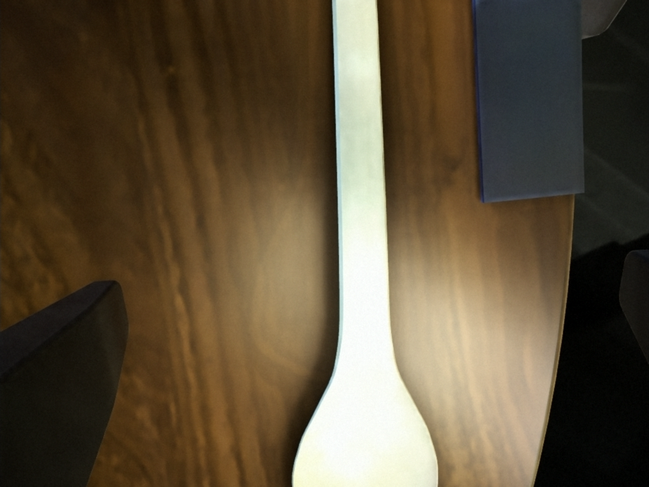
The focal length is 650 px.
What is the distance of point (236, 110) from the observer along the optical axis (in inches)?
6.06

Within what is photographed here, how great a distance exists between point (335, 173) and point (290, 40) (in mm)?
33

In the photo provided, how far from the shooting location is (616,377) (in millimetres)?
1365

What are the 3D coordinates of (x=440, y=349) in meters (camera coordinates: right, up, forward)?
(0.030, -0.028, 0.170)

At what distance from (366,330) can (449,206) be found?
39 millimetres

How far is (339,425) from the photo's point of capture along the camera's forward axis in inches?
6.49

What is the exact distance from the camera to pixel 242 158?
6.14 inches

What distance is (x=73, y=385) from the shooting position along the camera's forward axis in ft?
0.295

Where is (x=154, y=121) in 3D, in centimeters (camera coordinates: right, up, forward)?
(-4.0, 2.9, 15.2)

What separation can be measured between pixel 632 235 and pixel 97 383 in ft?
4.539

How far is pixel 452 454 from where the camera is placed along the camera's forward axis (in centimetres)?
17.5

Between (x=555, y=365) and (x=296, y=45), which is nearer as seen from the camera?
(x=296, y=45)

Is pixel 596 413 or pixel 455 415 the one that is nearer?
pixel 455 415

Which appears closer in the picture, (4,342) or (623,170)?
(4,342)

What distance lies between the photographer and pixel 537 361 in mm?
174

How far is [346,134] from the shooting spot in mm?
150

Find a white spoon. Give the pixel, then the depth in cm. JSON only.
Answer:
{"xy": [377, 416], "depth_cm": 16.6}

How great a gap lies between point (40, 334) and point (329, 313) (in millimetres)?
88
